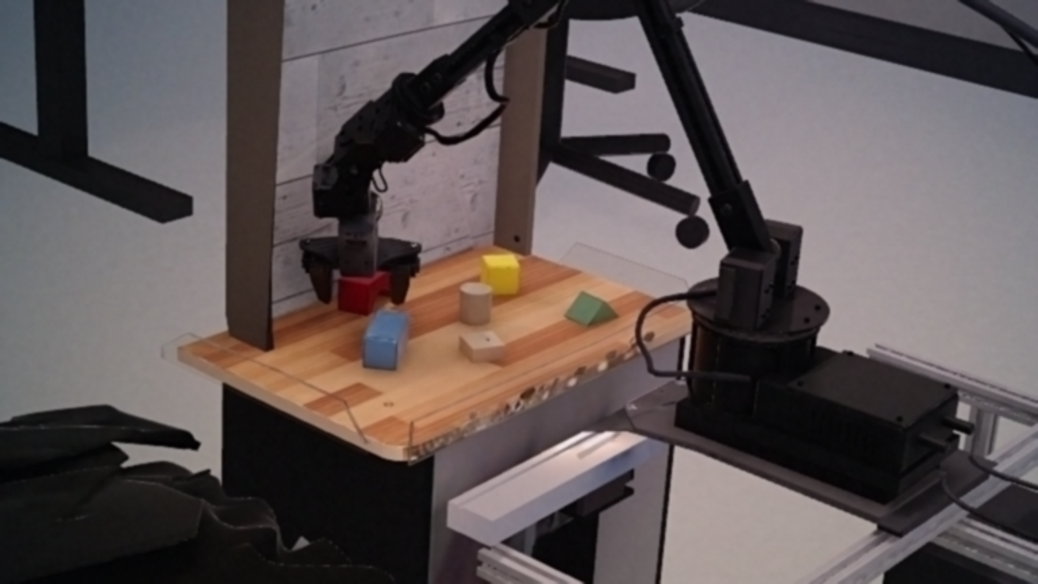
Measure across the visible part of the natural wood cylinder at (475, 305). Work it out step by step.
True size ≈ 3.8 cm
Edges: (475, 282), (475, 325)
Size in the image = 325 − 282 = 43 px
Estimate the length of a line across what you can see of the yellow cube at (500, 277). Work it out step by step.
True size ≈ 3.7 cm
Edges: (500, 255), (500, 296)
Size in the image = 296 − 255 = 41 px
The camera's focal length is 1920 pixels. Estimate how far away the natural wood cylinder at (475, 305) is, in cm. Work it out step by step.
Distance from the camera = focal length × true size ÷ size in the image = 1920 × 3.8 ÷ 43 = 169.7 cm
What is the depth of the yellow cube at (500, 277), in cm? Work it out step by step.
Distance from the camera = focal length × true size ÷ size in the image = 1920 × 3.7 ÷ 41 = 173.3 cm
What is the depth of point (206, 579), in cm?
126.0
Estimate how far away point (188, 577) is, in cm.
126.0
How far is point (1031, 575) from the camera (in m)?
1.366
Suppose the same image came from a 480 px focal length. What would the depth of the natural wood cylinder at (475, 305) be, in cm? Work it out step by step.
Distance from the camera = focal length × true size ÷ size in the image = 480 × 3.8 ÷ 43 = 42.4 cm
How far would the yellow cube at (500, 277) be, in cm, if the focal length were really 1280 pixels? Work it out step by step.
Distance from the camera = focal length × true size ÷ size in the image = 1280 × 3.7 ÷ 41 = 115.5 cm
